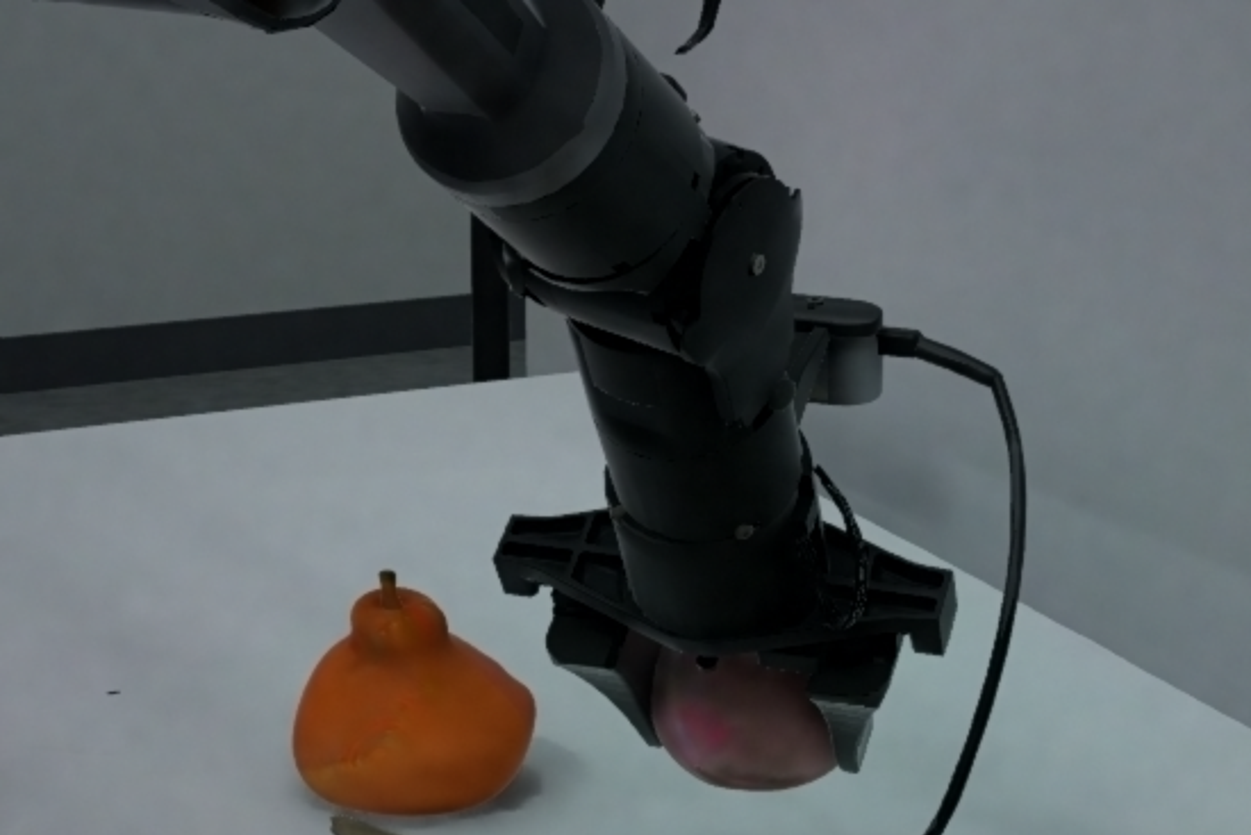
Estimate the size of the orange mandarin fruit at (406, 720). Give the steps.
Real size ≈ 8.5 cm
Endpoints: (320, 657), (502, 790)
Size in the image = √((502 − 320)² + (790 − 657)²) = 225 px
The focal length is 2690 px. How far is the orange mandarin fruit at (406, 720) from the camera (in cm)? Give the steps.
Depth = focal length × real size / size in the image = 2690 × 8.5 / 225 = 101.6 cm
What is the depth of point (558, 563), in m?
0.845
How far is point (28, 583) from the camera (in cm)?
123.3
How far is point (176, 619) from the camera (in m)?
1.195
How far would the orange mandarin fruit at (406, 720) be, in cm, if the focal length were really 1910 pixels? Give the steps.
Depth = focal length × real size / size in the image = 1910 × 8.5 / 225 = 72.2 cm
